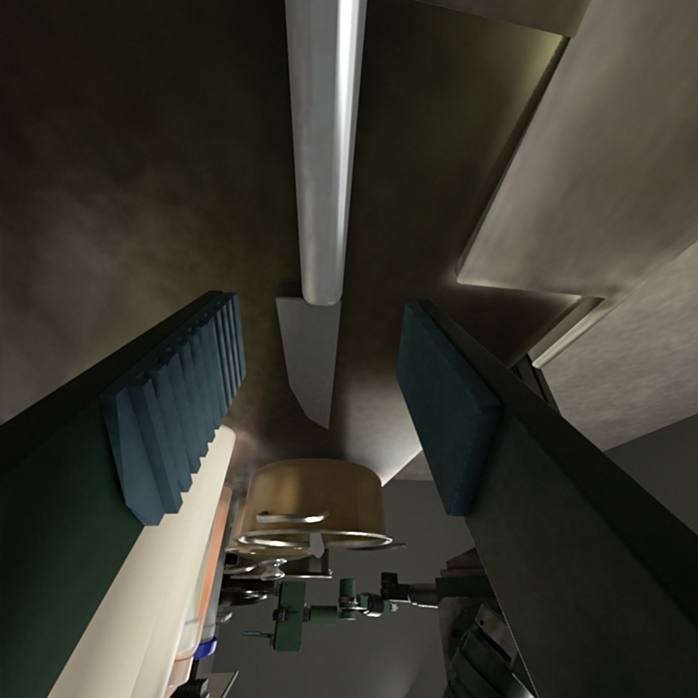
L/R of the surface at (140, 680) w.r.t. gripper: Left.
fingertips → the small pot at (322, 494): 326 mm.
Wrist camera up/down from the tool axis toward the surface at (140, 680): Down.
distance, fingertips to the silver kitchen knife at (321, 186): 57 mm.
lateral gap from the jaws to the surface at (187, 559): 112 mm to the left.
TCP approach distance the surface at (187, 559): 70 mm.
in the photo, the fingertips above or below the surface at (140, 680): Above.
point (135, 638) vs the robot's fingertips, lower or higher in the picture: Lower.
